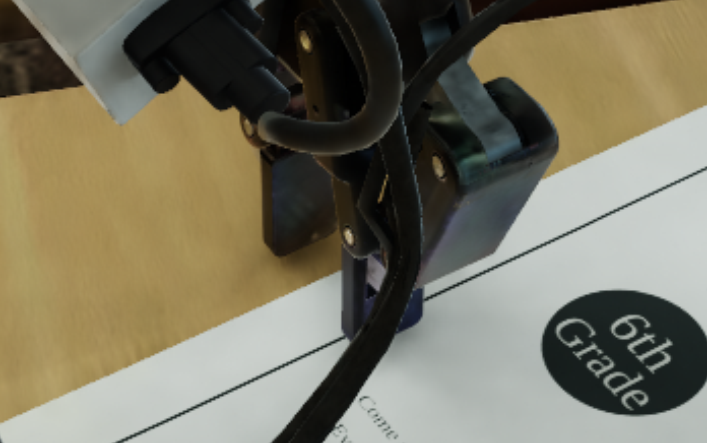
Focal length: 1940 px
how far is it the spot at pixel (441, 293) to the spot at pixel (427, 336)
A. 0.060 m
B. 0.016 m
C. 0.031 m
B. 0.016 m

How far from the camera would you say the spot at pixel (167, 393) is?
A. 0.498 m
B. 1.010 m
A. 0.498 m

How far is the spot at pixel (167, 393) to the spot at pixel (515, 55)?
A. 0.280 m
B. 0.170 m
B. 0.170 m

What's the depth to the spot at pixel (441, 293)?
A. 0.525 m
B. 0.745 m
A. 0.525 m

